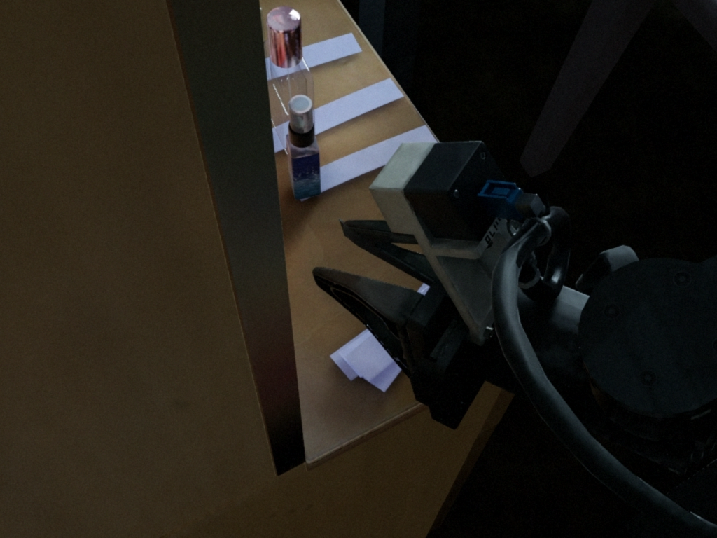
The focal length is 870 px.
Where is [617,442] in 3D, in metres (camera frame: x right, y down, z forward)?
(0.116, 0.077, 0.385)

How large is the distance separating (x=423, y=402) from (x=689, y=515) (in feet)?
0.523

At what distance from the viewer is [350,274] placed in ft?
1.436

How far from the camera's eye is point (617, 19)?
102.5 cm

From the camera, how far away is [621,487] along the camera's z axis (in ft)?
0.899

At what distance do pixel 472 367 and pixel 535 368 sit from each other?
5.05 inches

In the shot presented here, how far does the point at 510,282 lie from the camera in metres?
0.308

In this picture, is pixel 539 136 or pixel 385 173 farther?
pixel 539 136

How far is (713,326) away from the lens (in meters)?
0.298

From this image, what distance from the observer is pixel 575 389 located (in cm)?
38.0

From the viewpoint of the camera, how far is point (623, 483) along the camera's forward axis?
0.899ft

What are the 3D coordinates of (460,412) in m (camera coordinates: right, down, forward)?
(0.050, 0.071, 0.426)

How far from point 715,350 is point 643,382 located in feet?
0.086

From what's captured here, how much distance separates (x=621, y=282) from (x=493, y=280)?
4.7 cm

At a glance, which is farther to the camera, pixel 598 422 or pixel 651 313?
pixel 598 422

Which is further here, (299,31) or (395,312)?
(299,31)

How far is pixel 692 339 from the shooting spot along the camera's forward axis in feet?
0.979
